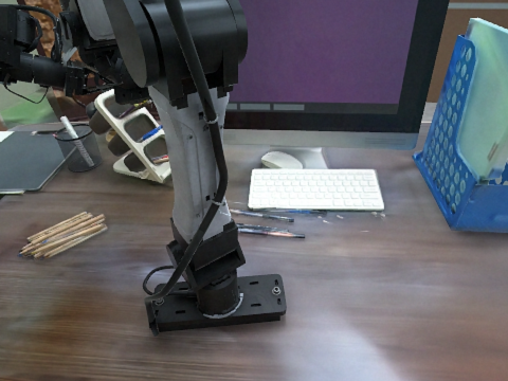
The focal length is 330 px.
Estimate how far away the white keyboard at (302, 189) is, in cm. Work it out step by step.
True span ≈ 28.9 cm
Edge pixels: (249, 189), (380, 189)
Span in the image = 380 - 249 = 131 px
Distance = focal length × true span / span in the image = 330 × 28.9 / 131 = 72.8 cm
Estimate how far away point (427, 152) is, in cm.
79.0
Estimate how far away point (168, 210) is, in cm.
71.7
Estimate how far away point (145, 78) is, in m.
0.25
